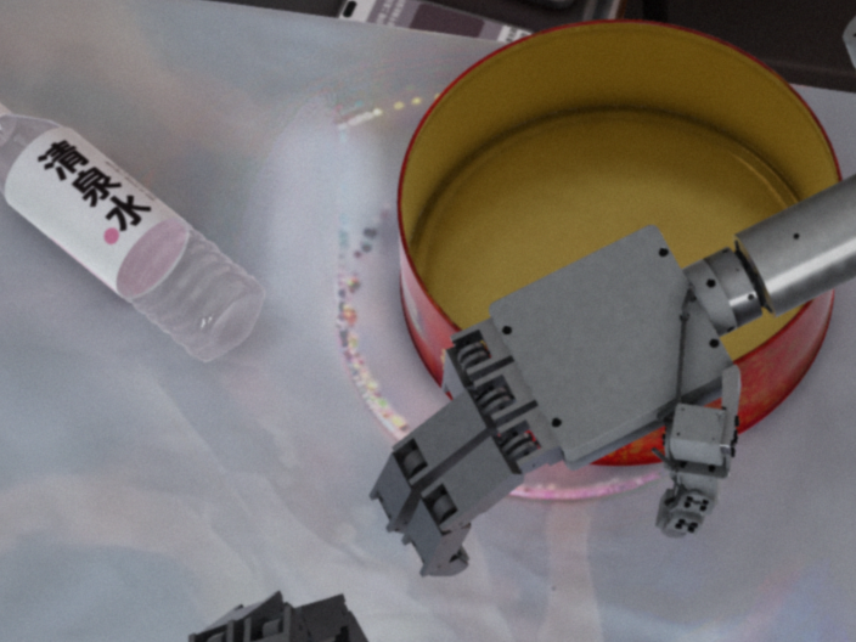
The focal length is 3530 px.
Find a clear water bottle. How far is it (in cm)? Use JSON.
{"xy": [105, 237], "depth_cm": 215.0}
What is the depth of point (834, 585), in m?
2.107
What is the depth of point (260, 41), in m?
2.303
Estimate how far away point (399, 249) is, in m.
2.221
